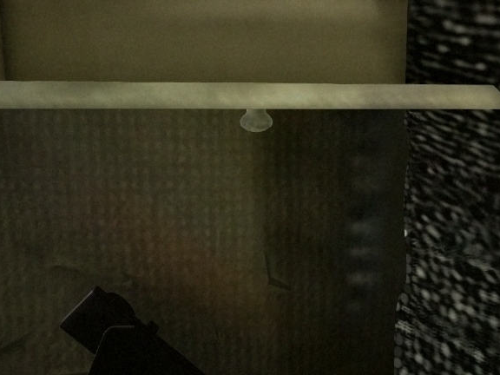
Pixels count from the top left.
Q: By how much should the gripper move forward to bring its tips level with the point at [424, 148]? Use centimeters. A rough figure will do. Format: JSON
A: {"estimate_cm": 23}
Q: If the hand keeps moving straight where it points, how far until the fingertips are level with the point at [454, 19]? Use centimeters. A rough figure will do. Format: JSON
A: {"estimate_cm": 18}
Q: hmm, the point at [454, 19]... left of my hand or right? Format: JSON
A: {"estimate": "right"}
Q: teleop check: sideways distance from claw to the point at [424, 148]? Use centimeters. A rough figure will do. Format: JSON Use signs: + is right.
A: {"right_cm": 7}
